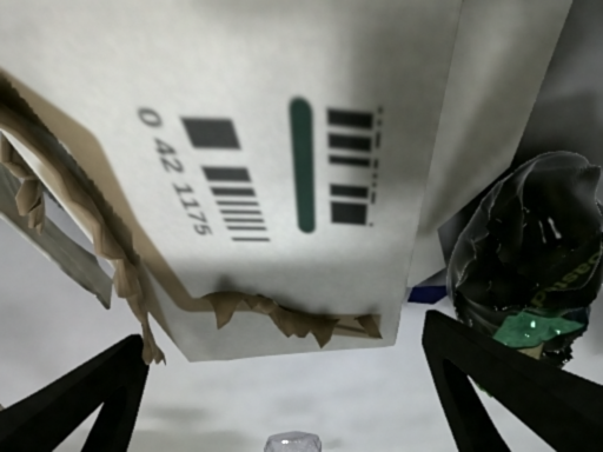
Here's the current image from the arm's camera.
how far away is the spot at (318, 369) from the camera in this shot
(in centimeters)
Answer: Looks like 20.9 centimeters.
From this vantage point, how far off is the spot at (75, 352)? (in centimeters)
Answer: Roughly 17.2 centimeters from the viewpoint.
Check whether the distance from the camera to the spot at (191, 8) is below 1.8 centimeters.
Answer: No
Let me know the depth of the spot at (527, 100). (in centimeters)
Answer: Close to 7.7 centimeters.
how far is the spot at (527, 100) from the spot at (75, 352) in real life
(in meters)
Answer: That's roughly 0.216 meters.
